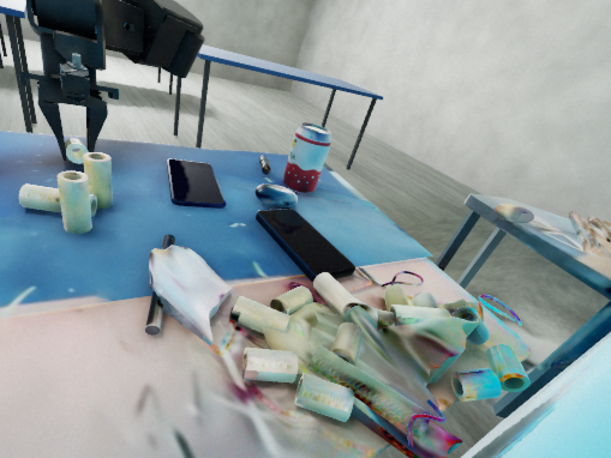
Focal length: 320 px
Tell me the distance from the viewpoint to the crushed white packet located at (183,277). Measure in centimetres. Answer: That's 29.3 cm.
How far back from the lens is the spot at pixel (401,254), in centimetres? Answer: Depth: 50.2 cm.
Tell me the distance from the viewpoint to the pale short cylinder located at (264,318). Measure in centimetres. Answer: It's about 27.6 cm away.
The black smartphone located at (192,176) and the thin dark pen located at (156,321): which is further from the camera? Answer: I'd go with the black smartphone.
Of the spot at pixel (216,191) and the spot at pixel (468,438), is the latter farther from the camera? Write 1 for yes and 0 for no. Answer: 1
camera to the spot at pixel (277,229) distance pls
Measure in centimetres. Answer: 43.3 cm from the camera.
